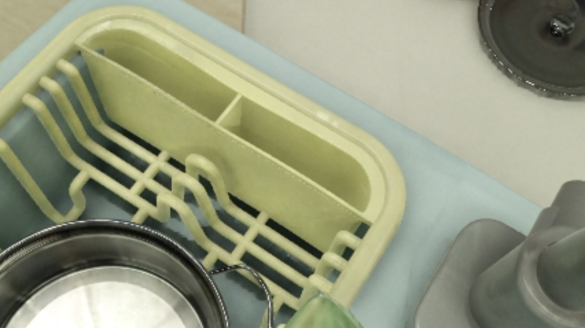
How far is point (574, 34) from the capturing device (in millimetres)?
391

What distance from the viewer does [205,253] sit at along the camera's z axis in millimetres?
281

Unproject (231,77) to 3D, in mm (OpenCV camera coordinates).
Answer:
(-22, -32, 241)

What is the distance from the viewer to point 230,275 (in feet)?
0.912

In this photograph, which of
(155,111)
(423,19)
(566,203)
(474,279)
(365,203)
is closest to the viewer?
(566,203)

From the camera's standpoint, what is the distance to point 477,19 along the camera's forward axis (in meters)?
0.396

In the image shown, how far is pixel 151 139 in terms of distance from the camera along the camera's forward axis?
0.272 m

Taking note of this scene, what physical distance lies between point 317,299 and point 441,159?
13.3cm

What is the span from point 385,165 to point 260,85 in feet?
0.177

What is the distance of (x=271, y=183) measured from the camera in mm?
241

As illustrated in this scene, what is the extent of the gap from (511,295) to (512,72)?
0.236 meters

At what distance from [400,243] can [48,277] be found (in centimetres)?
14.0

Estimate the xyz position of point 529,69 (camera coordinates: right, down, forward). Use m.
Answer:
(0.137, -0.055, 0.379)

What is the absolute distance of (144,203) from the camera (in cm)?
26.2

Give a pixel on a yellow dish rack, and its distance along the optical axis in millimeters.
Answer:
(241, 111), 247 millimeters

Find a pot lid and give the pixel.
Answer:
[582, 55]

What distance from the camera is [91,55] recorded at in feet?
0.800

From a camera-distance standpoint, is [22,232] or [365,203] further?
[22,232]

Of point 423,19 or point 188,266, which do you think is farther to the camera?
point 423,19
